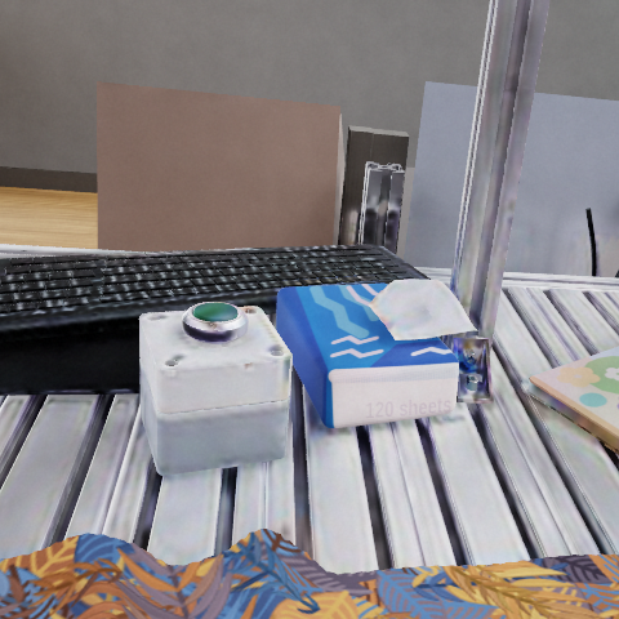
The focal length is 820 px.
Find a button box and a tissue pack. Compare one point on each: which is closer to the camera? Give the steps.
Button box: pixel (188, 390), depth ≈ 43.5 cm
Tissue pack: pixel (401, 356), depth ≈ 52.4 cm
Compare the depths: 43.5 < 52.4
Answer: button box
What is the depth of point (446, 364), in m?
0.53
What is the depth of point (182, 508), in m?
0.43
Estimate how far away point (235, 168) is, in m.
0.95
